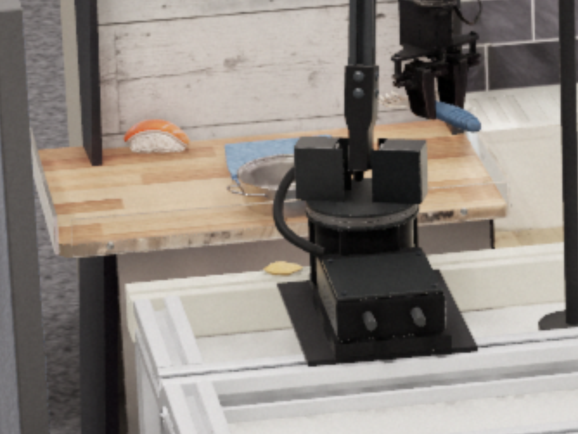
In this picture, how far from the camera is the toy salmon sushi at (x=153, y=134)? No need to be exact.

Close to 4.0 m.

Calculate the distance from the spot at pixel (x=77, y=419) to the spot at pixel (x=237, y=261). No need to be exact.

About 1.0 m.

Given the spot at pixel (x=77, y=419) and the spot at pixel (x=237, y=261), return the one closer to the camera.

I'd say the spot at pixel (x=237, y=261).

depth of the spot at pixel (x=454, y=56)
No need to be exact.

3.9 m from the camera.

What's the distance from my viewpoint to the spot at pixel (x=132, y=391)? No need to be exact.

Somewhere near 3.9 m.

